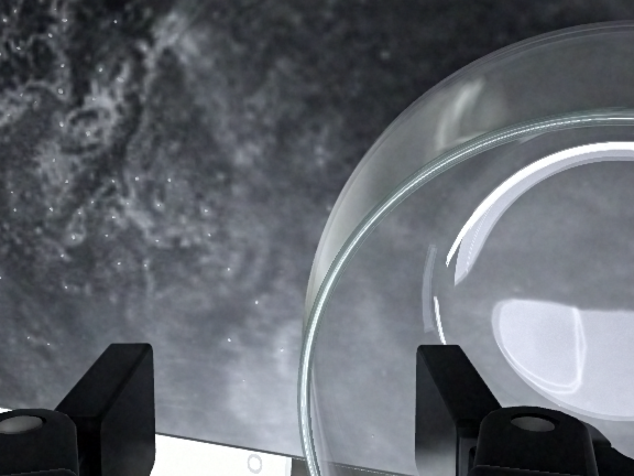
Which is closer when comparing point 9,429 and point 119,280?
point 9,429

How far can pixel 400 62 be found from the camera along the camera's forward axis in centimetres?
20.9

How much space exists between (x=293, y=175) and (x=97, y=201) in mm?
68

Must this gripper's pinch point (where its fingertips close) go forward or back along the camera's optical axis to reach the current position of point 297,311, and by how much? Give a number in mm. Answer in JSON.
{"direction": "forward", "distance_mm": 94}

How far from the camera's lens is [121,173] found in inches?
9.66

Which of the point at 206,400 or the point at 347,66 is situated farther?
the point at 206,400

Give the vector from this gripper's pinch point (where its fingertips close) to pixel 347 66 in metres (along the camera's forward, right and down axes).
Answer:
(0.078, 0.014, -0.074)

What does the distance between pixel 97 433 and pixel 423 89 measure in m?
0.139

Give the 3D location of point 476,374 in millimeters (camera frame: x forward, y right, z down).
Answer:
(116, 23, 20)

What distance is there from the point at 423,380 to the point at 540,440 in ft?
0.138

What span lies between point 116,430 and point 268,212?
0.129m

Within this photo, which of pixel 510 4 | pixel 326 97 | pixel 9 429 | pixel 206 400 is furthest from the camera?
pixel 206 400

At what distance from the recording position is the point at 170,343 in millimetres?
248

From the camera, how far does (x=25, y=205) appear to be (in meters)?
0.261

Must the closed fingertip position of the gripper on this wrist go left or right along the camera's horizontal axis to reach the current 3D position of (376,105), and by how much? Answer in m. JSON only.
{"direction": "right", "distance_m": 0.021}

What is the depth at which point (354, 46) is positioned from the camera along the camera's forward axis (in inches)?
8.37

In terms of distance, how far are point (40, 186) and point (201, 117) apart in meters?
0.065

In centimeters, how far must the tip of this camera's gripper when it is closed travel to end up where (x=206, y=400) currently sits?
11.6

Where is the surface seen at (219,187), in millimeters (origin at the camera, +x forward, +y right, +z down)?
(234, -29, -15)

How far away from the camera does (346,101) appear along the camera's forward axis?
216 millimetres

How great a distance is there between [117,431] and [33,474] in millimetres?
40

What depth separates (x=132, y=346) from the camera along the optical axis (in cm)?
12.8

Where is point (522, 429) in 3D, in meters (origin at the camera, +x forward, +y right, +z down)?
(0.087, 0.022, 0.021)

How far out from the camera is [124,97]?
241mm

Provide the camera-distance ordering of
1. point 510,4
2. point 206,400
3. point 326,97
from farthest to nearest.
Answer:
point 206,400, point 326,97, point 510,4

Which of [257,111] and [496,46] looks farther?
[257,111]

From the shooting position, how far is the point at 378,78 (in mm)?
212
